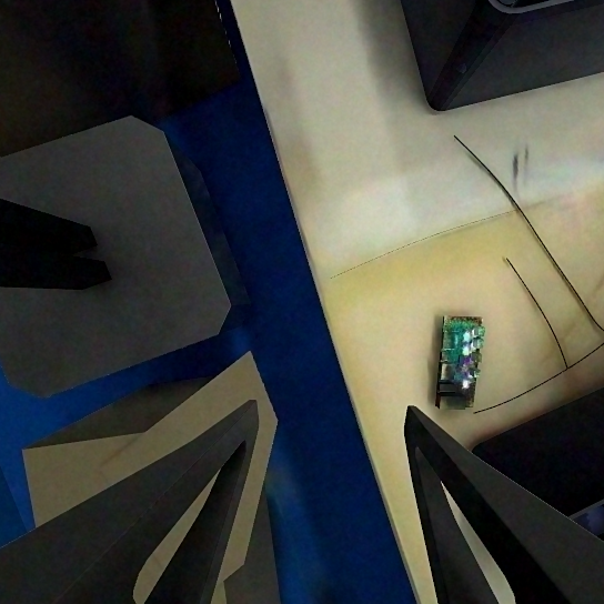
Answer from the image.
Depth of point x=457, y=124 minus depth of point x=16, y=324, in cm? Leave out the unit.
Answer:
-56.2
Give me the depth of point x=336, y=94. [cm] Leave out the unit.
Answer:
20.8
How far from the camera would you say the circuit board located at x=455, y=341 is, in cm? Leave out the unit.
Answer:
19.1
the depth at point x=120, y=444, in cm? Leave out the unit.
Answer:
58.3
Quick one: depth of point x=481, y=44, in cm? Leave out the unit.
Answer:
13.5
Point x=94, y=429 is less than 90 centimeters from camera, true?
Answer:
yep
